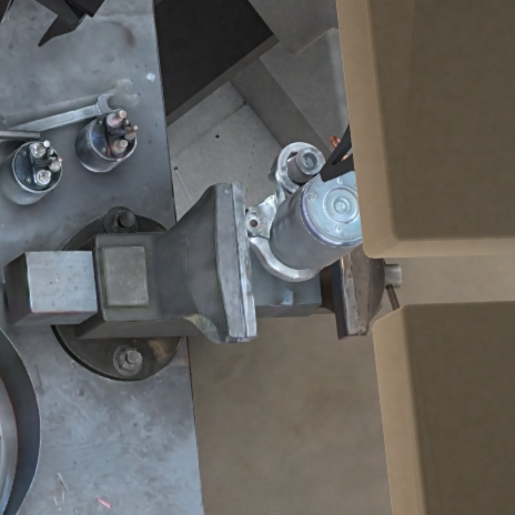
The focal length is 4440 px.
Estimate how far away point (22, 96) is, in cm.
428.8
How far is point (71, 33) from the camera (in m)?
4.32
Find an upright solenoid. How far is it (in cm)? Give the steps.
Location: (19, 184)
Edge pixels: (13, 152), (46, 193)
Span in pixels = sqrt((46 - 13)^2 + (193 - 152)^2) = 53 px
Actual span: about 5.0 cm
Distance from the camera = focal length * actual span / span in pixels = 4440 * 5.0 / 53 = 418.9 cm
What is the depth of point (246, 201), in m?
5.11
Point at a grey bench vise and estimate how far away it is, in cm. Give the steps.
Location: (206, 265)
Edge pixels: (137, 215), (170, 361)
Span in pixels = sqrt((170 - 137)^2 + (361 - 215)^2) = 150 px
Actual span: about 14.5 cm
Distance from the camera = focal length * actual span / span in pixels = 4440 * 14.5 / 150 = 429.2 cm
